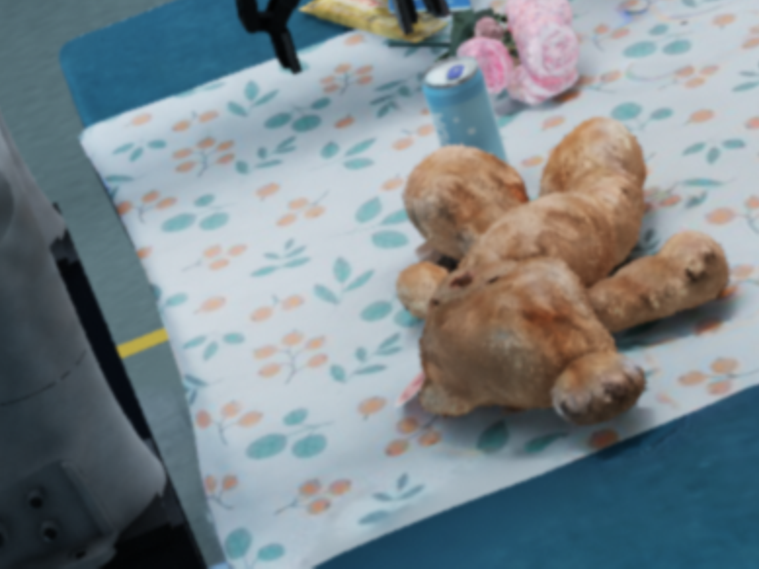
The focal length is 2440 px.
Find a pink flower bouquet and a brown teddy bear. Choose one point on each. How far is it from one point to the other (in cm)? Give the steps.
Pink flower bouquet: pixel (533, 10), depth ≈ 237.4 cm
Brown teddy bear: pixel (559, 299), depth ≈ 189.0 cm
Difference in the image plane ≈ 25.5 cm
Depth difference = 237.4 − 189.0 = 48.4 cm
Distance = √(difference in the image plane² + depth difference²) = √(25.5² + 48.4²) = 54.7 cm
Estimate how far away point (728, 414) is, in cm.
186.7
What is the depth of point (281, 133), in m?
2.471
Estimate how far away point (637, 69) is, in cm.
241.1
